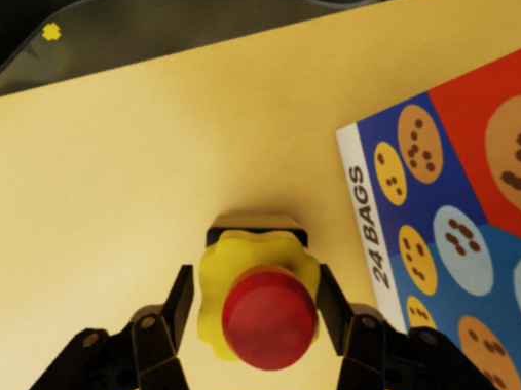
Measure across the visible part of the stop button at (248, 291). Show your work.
Actual size ≈ 5.9 cm
Edge pixels: (201, 291), (316, 293)
Size in pixels = √((316 − 201)² + (293 − 291)²) = 115 px
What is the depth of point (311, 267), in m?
0.124
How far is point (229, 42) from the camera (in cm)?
21.1
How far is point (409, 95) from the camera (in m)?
0.212
